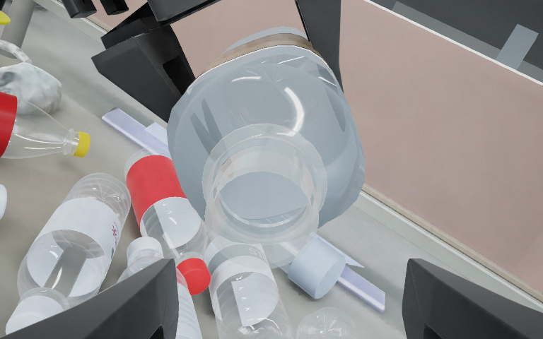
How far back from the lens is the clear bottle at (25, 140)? Depth: 51.2 centimetres.
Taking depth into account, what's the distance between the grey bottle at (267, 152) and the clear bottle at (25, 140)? Around 45.9 centimetres.
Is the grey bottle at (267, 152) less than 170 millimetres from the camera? yes
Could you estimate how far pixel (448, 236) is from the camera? Roughly 56.1 centimetres.
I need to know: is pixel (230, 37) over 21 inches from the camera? yes
